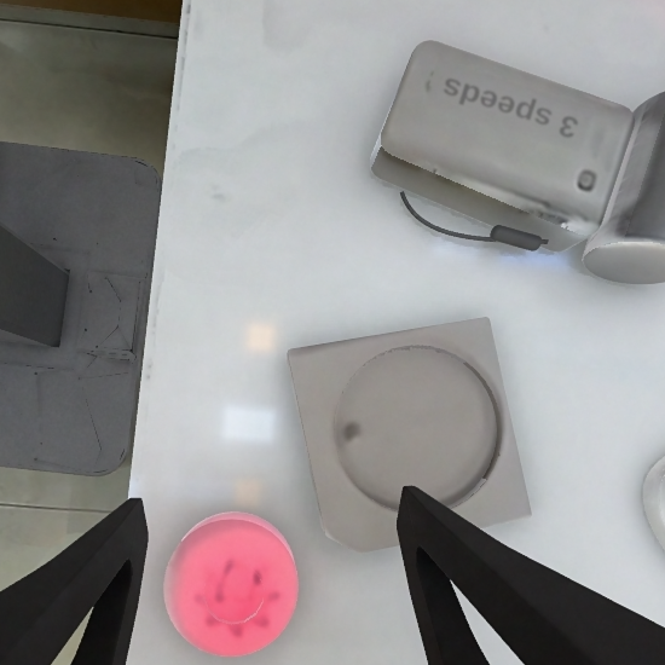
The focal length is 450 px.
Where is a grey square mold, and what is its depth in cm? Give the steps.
Pixel: (400, 438)
Edge pixels: (306, 455), (510, 412)
Size in pixels = √((510 - 306)² + (455 - 412)²) = 208 px
True size ≈ 7.8 cm
Distance from the camera = focal length × true size / size in pixels = 450 × 7.8 / 208 = 16.9 cm
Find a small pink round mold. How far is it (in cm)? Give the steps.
Pixel: (236, 585)
Edge pixels: (200, 649), (264, 520)
Size in pixels = √((264 - 200)² + (649 - 520)²) = 144 px
True size ≈ 5.0 cm
Distance from the camera = focal length × true size / size in pixels = 450 × 5.0 / 144 = 15.6 cm
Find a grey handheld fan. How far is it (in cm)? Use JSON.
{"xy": [454, 110], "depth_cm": 16.7}
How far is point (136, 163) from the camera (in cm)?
70.4
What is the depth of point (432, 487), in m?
0.17
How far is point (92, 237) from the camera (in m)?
0.70
